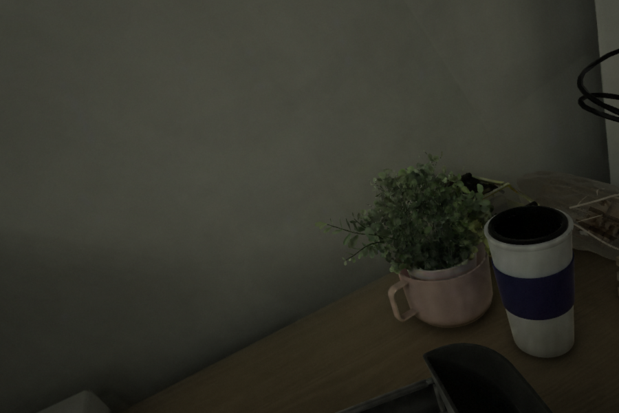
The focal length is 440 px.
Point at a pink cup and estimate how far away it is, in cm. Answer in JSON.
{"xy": [463, 293], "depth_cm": 56.3}
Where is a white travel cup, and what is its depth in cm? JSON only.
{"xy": [516, 233], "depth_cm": 52.4}
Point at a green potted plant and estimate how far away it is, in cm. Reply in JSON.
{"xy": [452, 213], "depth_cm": 59.0}
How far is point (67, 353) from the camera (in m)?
0.625
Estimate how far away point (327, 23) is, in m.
0.662
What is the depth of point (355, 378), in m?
0.569
